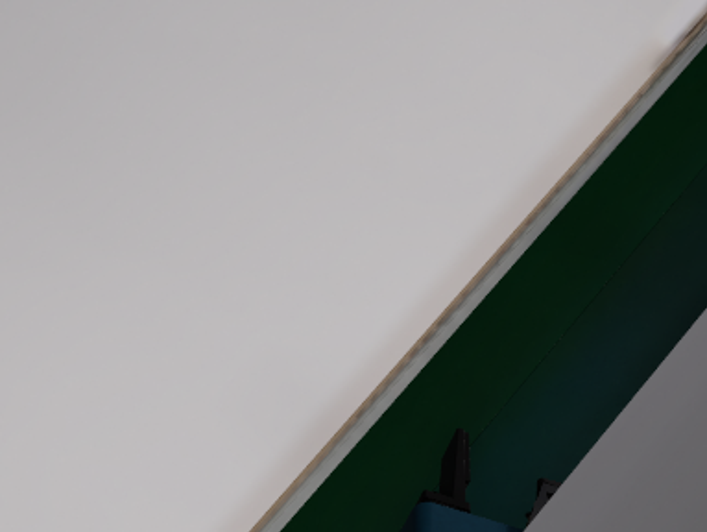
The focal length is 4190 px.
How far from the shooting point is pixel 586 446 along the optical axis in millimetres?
2465

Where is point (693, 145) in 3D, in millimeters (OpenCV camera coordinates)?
(211, -75, 2597)

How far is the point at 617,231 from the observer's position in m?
2.549

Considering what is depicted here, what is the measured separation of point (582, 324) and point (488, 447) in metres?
0.111

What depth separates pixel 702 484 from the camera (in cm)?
114.9

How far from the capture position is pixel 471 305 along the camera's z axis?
1.997 metres

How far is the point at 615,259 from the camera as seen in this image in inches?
99.94

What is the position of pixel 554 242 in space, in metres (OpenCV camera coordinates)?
(0.122, -0.014, 2.533)

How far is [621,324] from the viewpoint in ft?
8.252

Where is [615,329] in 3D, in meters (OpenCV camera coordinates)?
(0.157, 0.038, 2.512)

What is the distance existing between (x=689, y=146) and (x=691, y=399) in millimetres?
1442

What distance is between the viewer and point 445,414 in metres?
2.451

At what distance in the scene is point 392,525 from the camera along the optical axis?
2.404m

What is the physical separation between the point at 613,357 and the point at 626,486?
136.1 cm

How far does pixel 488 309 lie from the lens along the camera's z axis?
249.7cm
